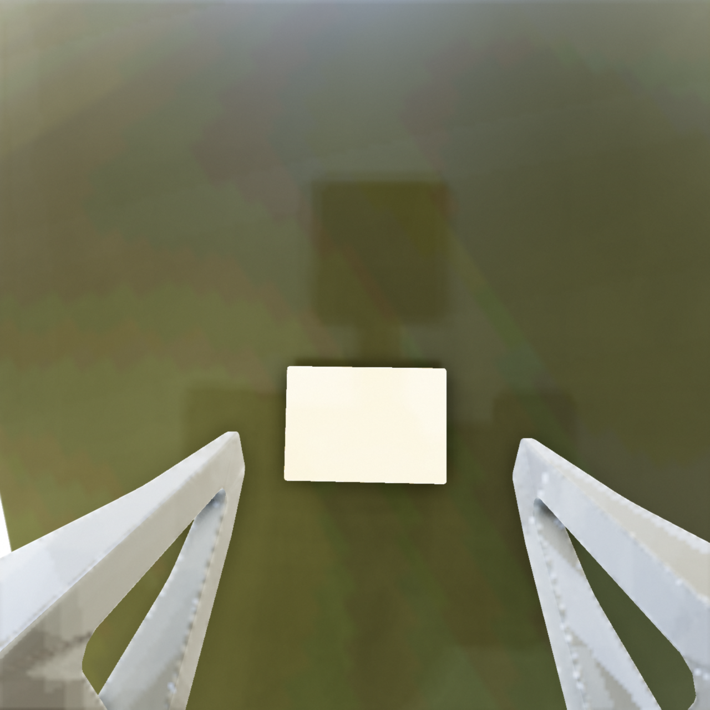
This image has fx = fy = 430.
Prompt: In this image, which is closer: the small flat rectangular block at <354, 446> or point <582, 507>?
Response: point <582, 507>

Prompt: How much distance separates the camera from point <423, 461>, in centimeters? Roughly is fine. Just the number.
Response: 13

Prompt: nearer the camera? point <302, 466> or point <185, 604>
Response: point <185, 604>

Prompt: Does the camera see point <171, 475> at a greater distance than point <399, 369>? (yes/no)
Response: No.

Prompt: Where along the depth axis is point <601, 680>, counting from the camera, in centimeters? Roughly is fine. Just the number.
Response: 8

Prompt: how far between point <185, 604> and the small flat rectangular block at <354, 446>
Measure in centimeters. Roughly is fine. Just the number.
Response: 6

